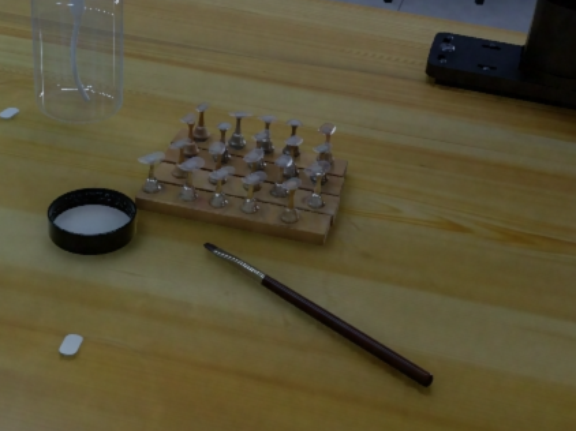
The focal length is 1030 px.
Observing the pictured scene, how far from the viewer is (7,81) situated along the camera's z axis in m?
0.721

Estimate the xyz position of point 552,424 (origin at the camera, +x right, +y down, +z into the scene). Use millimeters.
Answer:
(122, 97, 477)

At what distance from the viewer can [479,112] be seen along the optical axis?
0.748 metres

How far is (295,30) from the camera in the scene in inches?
33.27

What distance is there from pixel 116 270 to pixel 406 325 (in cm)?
15.5

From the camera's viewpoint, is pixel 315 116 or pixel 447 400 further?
pixel 315 116

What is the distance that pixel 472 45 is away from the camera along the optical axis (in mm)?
812

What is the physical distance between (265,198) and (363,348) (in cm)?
13.4

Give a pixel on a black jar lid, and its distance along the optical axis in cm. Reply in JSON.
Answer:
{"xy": [112, 212], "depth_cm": 58.7}

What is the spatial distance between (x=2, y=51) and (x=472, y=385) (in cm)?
45.0

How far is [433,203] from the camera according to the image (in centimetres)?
63.5

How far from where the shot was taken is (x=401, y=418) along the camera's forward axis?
47.2 centimetres

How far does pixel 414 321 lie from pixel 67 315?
0.580ft

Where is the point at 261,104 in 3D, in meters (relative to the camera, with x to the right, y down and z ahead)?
(-0.019, -0.078, 0.727)

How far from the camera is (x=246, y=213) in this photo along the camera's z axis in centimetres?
58.8

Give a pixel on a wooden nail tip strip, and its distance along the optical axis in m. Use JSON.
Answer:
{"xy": [314, 224], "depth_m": 0.586}

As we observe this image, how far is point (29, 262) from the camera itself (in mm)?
545

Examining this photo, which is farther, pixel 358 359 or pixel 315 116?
pixel 315 116

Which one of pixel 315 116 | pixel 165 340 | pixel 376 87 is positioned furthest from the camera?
pixel 376 87
